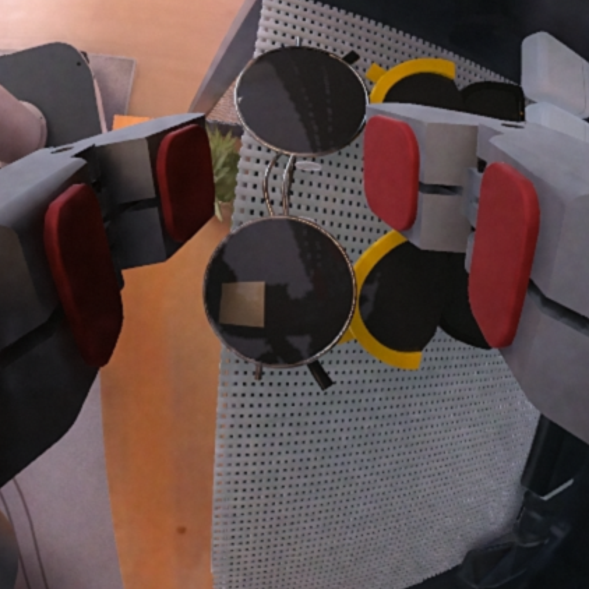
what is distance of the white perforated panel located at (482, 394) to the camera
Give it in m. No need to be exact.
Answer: ~0.24 metres
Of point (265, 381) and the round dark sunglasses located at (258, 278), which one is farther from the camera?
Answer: point (265, 381)
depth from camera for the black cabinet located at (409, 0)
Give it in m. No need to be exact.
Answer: ~0.18 metres
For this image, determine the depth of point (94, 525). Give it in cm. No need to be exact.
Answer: ~147 centimetres
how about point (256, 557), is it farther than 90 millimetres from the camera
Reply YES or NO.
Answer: YES
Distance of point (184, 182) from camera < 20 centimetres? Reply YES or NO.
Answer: YES
